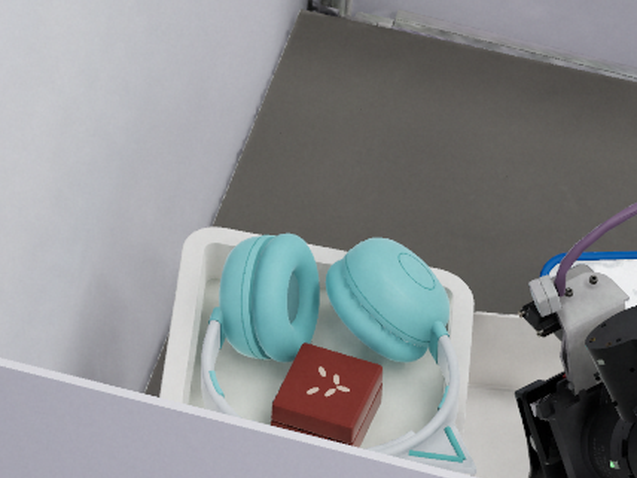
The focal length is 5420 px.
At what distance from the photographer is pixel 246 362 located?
11.869 feet

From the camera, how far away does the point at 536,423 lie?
3.433 m

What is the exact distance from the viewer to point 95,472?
2752 mm

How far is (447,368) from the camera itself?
357.3cm

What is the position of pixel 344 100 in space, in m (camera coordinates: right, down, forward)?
(0.020, -0.105, 4.124)

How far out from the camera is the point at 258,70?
4096mm

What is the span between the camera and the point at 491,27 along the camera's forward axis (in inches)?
166.61

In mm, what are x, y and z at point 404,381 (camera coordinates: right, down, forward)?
(57, 95, 3610)

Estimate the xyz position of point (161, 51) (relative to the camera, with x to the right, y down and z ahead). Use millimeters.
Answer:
(-108, -129, 3724)

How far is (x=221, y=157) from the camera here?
402.8cm

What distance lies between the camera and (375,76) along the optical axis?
13.592ft

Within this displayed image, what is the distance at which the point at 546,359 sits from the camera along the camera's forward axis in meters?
3.691
